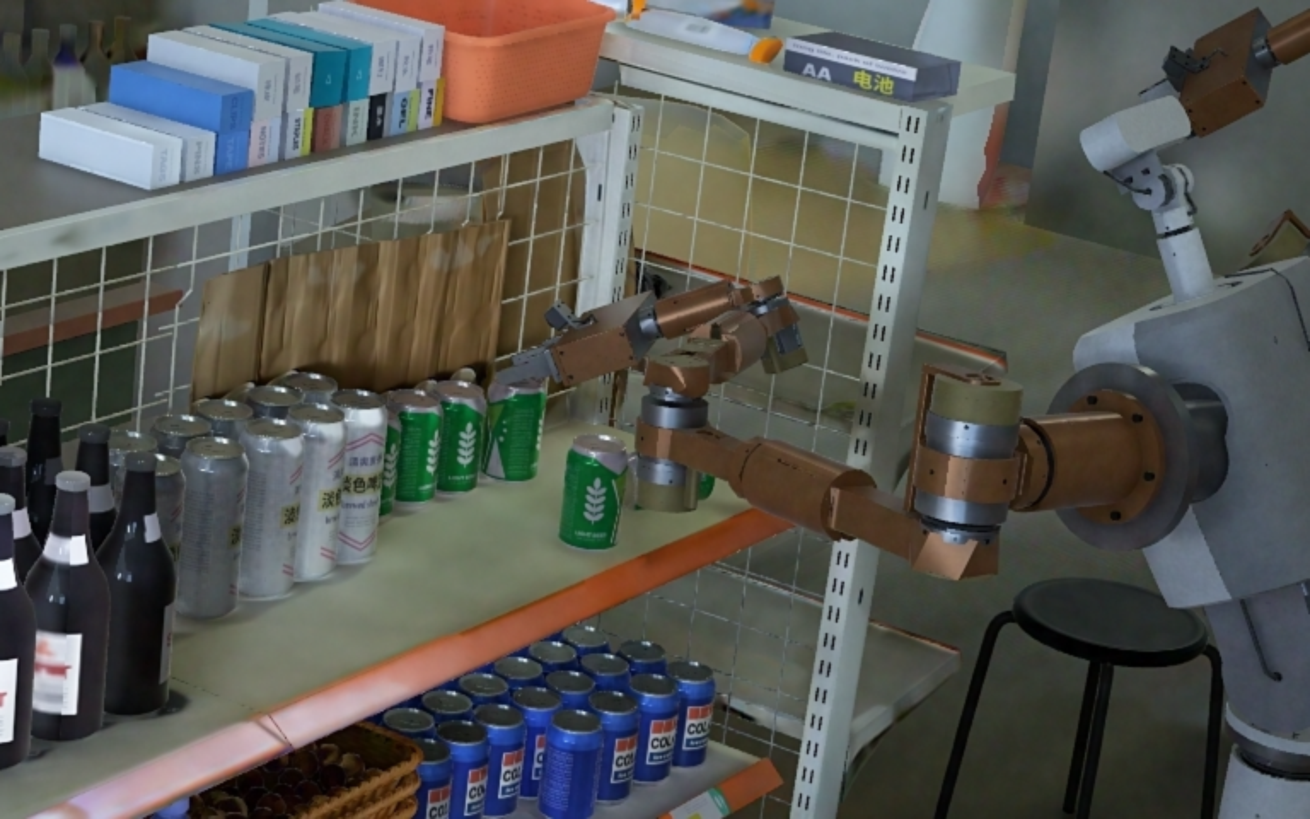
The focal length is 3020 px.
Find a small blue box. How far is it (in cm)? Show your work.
Location: (208, 108)
Endpoints: (111, 79), (252, 117)
Size in the image = sqrt((252 - 111)^2 + (117 - 79)^2) = 146 px
True size ≈ 14.9 cm
Distance = focal length * true size / size in the image = 3020 * 14.9 / 146 = 308.2 cm
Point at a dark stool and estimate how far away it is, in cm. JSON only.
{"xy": [1164, 633], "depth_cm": 445.9}
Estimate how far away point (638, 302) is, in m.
3.20
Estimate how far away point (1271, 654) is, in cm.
278.4
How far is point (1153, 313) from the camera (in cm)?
276.9
